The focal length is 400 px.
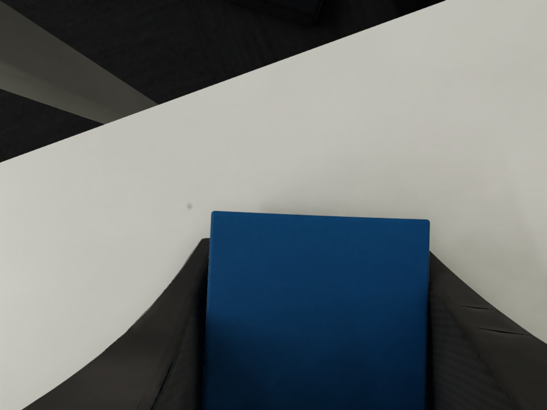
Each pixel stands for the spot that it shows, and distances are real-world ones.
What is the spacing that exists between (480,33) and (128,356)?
156mm

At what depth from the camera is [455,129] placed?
0.149 metres

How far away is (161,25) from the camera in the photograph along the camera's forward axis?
87.0cm

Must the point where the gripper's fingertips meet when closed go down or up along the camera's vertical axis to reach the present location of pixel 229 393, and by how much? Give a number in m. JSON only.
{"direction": "down", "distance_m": 0.024}

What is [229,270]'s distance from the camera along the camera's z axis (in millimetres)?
89

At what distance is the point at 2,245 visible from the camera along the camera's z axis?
15.4 centimetres

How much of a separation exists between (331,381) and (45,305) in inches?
4.74

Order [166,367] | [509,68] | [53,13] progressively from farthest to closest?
1. [53,13]
2. [509,68]
3. [166,367]

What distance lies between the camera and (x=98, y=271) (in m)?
0.154

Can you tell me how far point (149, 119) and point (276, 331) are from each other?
0.321 ft

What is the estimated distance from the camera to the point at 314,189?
0.495ft

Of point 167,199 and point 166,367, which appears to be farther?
point 167,199

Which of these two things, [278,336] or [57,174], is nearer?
[278,336]

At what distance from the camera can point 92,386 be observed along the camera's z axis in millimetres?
66

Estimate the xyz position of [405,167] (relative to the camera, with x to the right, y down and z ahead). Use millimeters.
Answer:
(50, -14, 150)

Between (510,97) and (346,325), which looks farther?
(510,97)

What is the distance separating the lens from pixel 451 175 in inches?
5.91

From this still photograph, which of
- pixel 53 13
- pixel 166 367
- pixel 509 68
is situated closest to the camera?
pixel 166 367

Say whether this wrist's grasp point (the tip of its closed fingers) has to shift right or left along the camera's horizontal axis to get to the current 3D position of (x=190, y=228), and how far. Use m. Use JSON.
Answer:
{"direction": "left", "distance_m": 0.041}

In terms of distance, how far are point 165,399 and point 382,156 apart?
0.114 metres

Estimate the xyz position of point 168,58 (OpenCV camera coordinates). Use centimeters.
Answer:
(-22.9, -32.0, 87.3)

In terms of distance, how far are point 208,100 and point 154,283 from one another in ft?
0.238

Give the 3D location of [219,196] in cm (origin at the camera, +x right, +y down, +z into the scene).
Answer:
(-2.1, -0.3, 15.2)

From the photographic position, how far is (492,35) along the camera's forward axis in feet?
0.483

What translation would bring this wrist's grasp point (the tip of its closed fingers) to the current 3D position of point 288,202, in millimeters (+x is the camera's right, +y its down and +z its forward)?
(-4, -18, 31)

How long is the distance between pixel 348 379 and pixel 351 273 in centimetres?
2.4

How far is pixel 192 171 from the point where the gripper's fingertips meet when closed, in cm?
5.8
